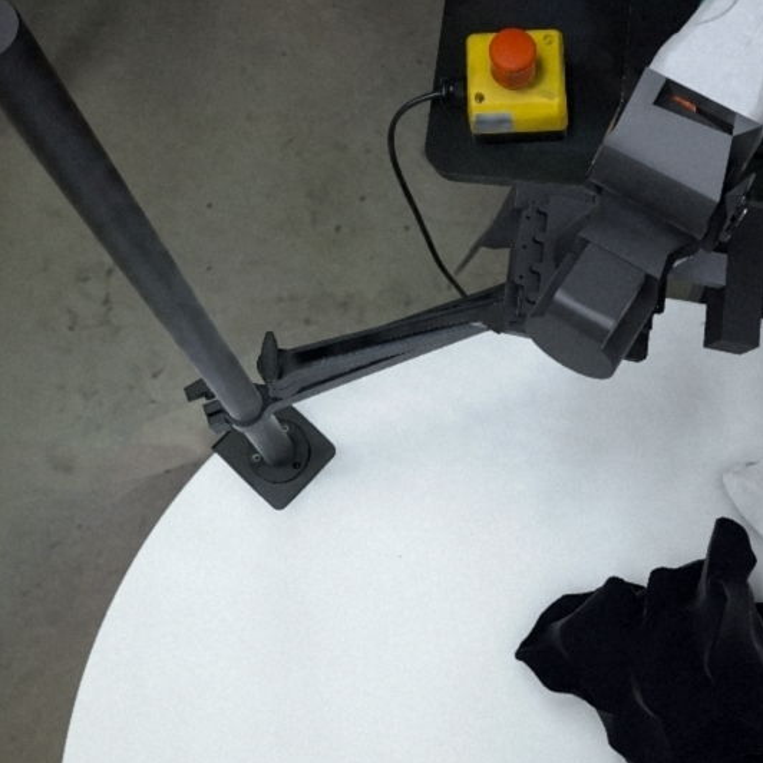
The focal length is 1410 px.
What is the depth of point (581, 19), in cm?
120.7
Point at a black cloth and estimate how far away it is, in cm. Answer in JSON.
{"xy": [729, 674], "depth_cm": 98.0}
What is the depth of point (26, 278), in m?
2.095
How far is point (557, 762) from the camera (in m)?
1.123
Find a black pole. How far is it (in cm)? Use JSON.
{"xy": [36, 103], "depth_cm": 55.0}
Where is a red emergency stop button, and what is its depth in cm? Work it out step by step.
Position in the image: (518, 49)
Opposite edges: (512, 29), (512, 88)
Span in pixels = 88 - 29 = 59 px
Physical span ≈ 4.9 cm
Depth = focal length * physical span / span in pixels = 1410 * 4.9 / 59 = 117.1 cm
